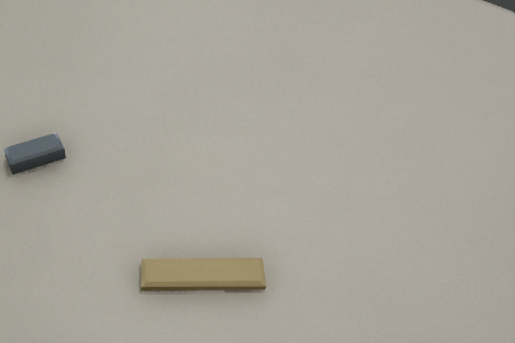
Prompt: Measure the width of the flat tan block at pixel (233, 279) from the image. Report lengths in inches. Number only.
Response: 0.4

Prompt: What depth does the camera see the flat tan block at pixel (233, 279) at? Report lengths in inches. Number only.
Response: 7.7

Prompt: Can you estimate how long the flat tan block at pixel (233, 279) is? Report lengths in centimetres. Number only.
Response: 4.0

